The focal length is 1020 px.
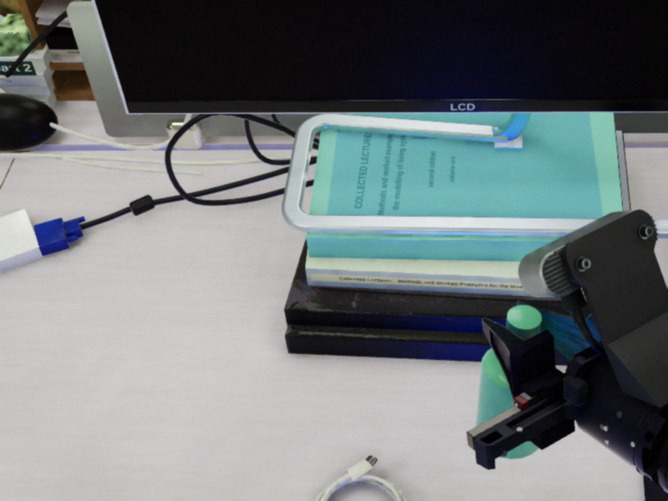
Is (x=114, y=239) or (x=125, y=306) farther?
(x=114, y=239)

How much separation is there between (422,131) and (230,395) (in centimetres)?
28.7

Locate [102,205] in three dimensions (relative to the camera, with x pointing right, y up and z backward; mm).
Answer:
(-235, 45, -1038)

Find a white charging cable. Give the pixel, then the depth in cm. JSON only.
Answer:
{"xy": [359, 468], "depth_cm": 77.7}

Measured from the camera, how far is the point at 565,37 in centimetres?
74.0

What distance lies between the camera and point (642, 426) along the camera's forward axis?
521 mm

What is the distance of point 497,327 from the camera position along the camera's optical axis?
62.7cm

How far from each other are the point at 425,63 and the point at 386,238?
149mm

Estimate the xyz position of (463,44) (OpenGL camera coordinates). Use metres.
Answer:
(0.095, 0.151, -0.753)

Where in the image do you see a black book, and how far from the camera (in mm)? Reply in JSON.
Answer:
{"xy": [441, 349], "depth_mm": 853}

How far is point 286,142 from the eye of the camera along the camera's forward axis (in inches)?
42.53

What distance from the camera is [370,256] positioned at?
2.801 feet

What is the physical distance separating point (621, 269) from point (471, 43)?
0.901 ft

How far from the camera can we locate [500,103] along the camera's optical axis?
0.791 meters

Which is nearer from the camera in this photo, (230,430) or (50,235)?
(230,430)

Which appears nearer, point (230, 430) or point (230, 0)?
point (230, 0)

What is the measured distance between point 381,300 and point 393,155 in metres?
0.137

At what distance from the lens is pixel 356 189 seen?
880 mm

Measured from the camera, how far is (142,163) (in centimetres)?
106.5
